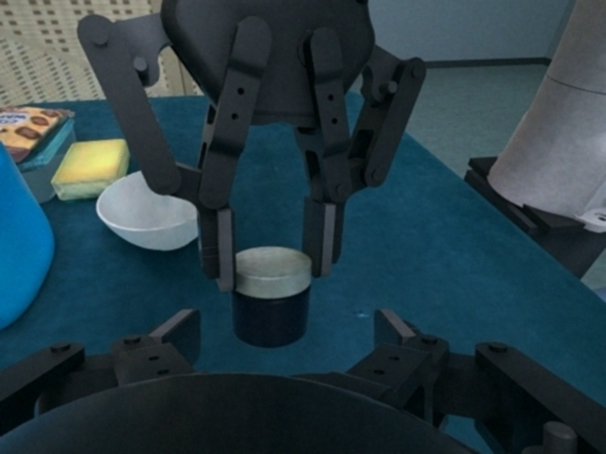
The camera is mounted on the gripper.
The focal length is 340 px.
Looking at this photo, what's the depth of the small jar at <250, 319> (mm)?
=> Approx. 155 mm
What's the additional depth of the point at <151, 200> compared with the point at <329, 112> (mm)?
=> Approx. 250 mm
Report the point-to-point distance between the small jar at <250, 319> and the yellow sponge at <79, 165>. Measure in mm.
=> Approx. 391 mm
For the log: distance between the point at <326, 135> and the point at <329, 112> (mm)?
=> Approx. 9 mm
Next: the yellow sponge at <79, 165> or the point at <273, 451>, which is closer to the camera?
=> The point at <273, 451>
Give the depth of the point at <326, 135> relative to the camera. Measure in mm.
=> Approx. 138 mm
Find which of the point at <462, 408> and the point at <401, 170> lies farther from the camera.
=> The point at <401, 170>
